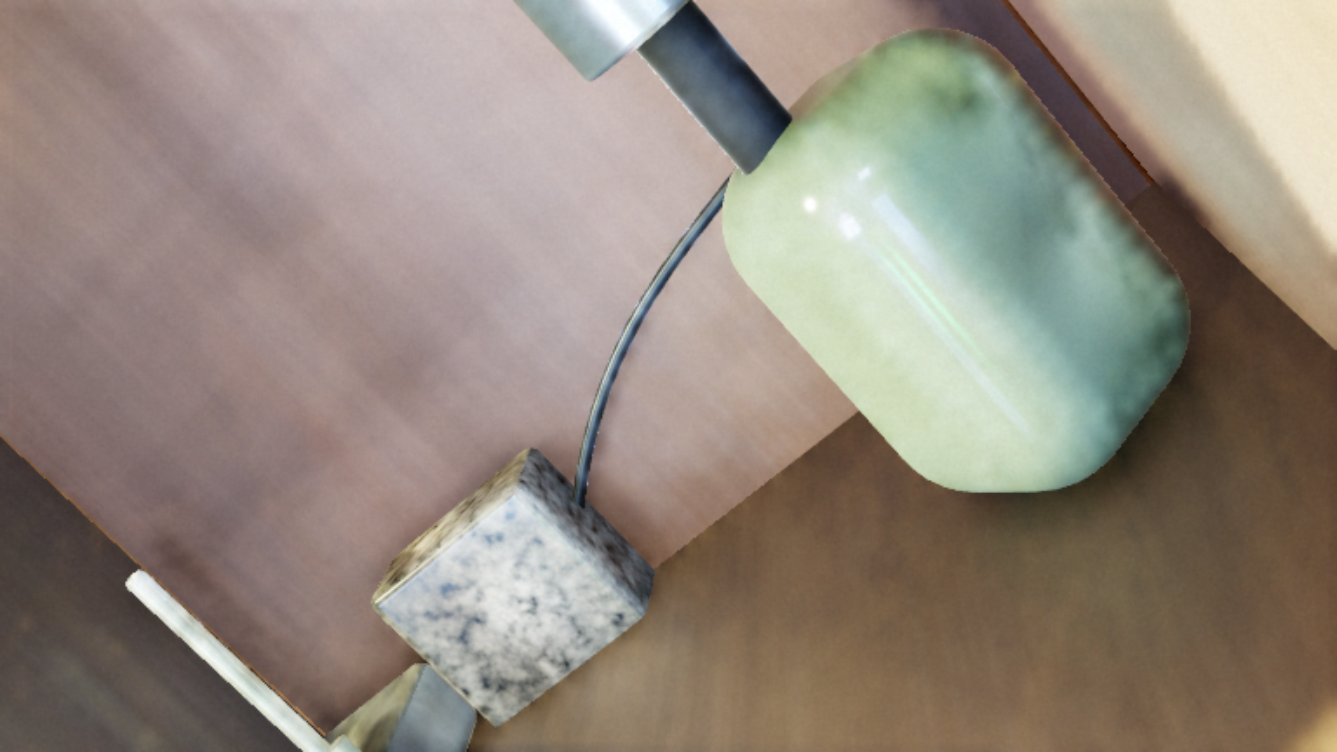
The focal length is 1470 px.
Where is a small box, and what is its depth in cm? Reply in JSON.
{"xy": [512, 592], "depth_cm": 46.2}
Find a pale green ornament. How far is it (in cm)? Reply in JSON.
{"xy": [911, 249], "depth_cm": 29.1}
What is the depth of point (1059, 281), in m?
0.30
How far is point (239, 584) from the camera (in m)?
0.50
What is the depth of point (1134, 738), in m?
0.24
